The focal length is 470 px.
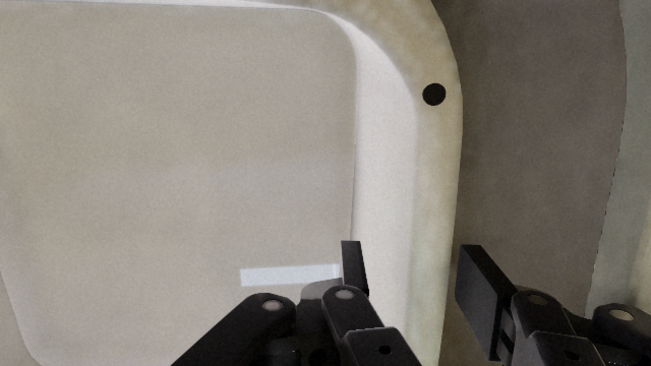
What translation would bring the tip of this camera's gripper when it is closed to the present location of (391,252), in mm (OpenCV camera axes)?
(-2, -1, 29)

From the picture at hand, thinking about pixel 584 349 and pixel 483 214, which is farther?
pixel 483 214

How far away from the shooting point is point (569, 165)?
15.9cm

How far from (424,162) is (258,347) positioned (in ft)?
0.237

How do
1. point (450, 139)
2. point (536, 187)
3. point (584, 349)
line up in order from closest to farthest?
1. point (584, 349)
2. point (450, 139)
3. point (536, 187)

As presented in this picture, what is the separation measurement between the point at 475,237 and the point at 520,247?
55 mm

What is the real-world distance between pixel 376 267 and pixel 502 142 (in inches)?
3.39

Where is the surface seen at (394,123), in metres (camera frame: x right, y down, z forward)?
(0.026, -0.023, 0.179)

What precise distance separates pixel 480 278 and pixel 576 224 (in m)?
0.043

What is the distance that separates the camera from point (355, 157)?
31.4 centimetres

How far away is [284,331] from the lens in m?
0.110

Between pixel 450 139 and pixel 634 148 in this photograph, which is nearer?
pixel 634 148

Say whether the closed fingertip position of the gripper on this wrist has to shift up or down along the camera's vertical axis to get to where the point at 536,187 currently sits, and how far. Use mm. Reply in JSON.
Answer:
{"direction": "up", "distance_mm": 29}

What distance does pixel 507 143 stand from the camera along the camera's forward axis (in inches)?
8.10

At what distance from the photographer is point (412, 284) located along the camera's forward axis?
16.2 cm

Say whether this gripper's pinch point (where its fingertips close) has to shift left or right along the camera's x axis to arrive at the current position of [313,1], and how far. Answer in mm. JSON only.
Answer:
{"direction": "left", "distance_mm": 32}

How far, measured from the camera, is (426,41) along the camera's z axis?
12.4 centimetres

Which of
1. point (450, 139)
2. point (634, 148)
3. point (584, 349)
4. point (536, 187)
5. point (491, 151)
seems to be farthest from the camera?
point (491, 151)

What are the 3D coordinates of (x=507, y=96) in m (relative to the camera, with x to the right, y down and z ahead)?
(0.078, -0.037, 0.201)

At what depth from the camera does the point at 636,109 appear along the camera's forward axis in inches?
4.39

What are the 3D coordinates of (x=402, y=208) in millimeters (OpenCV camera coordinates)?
(28, 9, 170)

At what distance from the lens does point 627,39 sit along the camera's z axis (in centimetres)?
10.8

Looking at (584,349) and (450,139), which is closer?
(584,349)

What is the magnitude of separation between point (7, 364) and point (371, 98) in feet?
1.155

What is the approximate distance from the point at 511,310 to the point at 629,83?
0.207 ft

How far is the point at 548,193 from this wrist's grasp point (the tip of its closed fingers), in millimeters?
60

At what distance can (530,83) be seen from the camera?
0.587 feet
